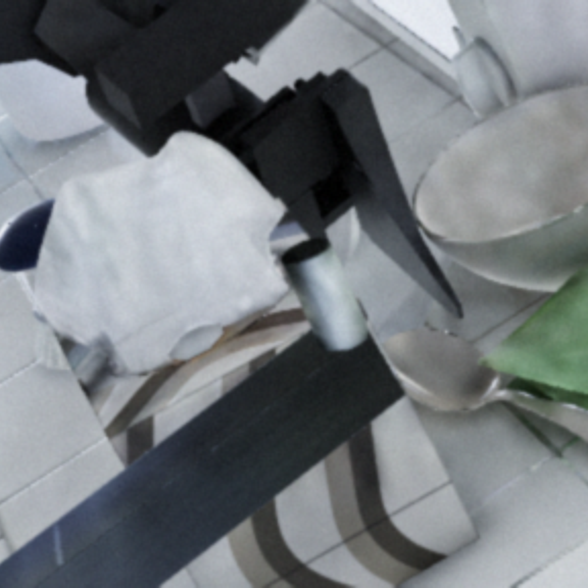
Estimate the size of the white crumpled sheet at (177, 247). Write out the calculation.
Actual size ≈ 10.4 cm
Opposite edges: (38, 307), (279, 204)
Size in pixels = √((279 - 38)² + (307 - 204)²) = 262 px
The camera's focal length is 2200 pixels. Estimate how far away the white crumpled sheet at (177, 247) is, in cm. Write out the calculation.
Depth = focal length × actual size / size in pixels = 2200 × 10.4 / 262 = 87.3 cm
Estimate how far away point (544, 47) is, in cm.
109.1
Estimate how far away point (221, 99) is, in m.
1.030
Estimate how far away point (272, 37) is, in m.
1.079
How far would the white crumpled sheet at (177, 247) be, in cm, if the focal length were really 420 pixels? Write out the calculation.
Depth = focal length × actual size / size in pixels = 420 × 10.4 / 262 = 16.7 cm
